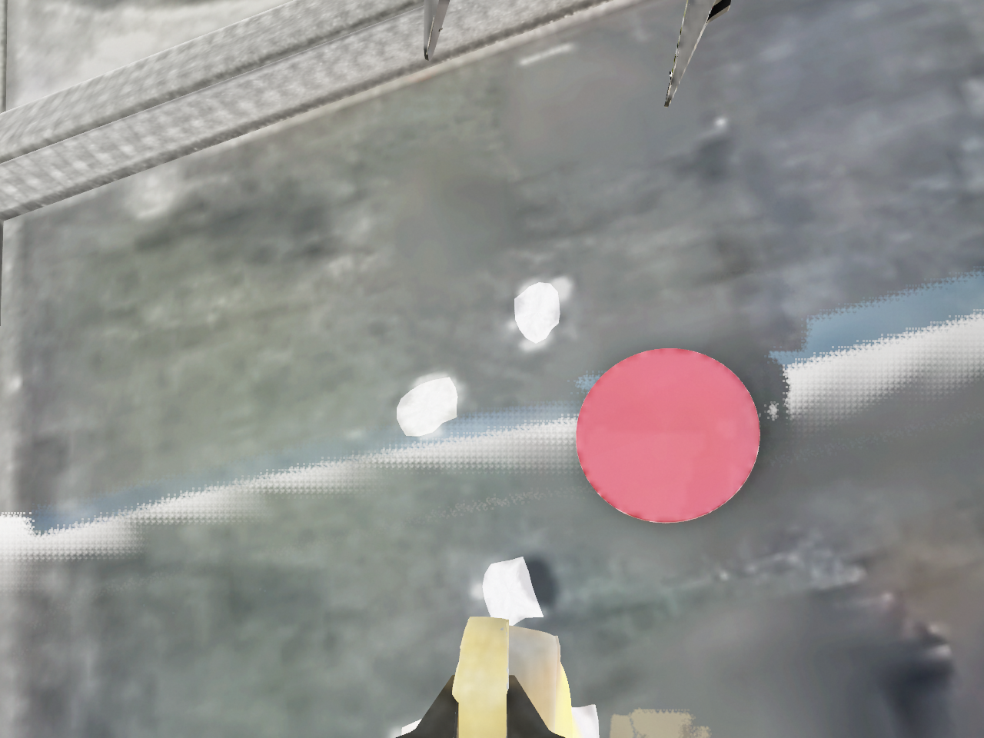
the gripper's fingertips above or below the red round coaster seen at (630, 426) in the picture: below
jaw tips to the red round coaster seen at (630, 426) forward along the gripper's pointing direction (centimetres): 29.3
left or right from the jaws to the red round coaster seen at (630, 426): right
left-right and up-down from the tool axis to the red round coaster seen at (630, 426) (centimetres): 7.1 right, 4.0 down
